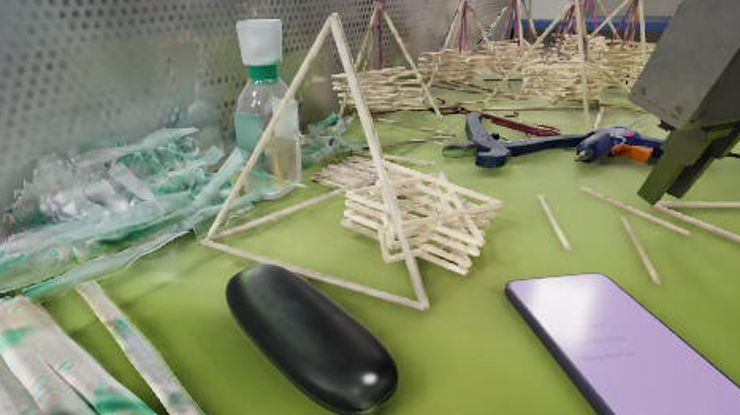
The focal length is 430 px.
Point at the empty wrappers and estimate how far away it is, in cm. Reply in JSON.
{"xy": [61, 217], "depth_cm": 34.9}
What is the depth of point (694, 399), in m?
0.20
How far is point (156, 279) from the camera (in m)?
0.33
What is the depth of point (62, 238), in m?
0.33
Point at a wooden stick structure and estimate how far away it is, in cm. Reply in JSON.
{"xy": [583, 84], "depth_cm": 56.2}
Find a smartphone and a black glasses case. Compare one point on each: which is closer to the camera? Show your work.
Smartphone: pixel (683, 411), depth ≈ 20.0 cm
Black glasses case: pixel (286, 331), depth ≈ 23.2 cm
Comparison: 20.0 < 23.2
Answer: smartphone
